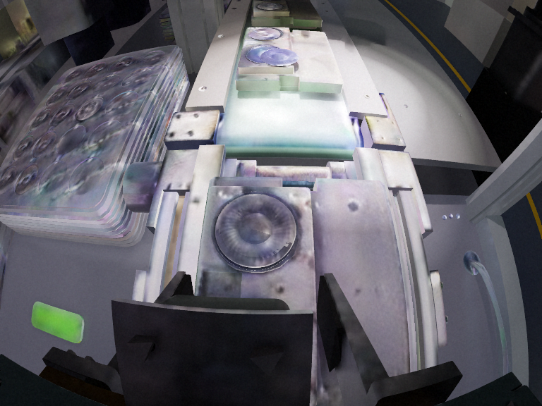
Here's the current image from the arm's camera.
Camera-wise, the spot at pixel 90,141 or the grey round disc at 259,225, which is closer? The grey round disc at 259,225 is closer to the camera.
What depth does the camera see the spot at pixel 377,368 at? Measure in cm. It's roughly 6.2 centimeters from the lens.
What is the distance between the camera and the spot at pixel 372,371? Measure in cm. Maybe 6.1 centimeters.
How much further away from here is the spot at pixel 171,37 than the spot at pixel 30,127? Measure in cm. About 26.3 centimeters further away.
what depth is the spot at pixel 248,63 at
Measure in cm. About 26.5 centimeters.
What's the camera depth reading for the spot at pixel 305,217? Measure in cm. Somewhere near 14.8 centimeters.
